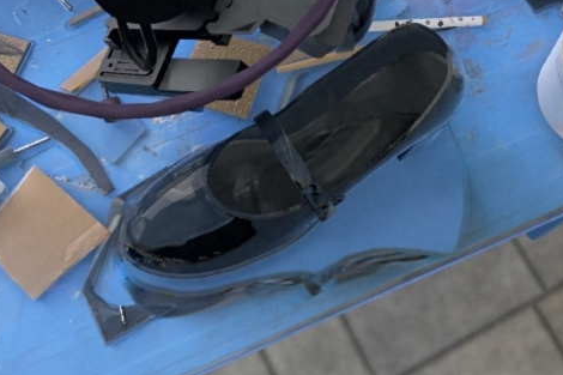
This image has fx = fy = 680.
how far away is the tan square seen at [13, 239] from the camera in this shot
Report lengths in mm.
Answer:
454
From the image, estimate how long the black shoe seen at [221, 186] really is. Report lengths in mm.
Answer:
240
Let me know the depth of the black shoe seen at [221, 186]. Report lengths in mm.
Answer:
465
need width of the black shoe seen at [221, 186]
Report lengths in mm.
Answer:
78
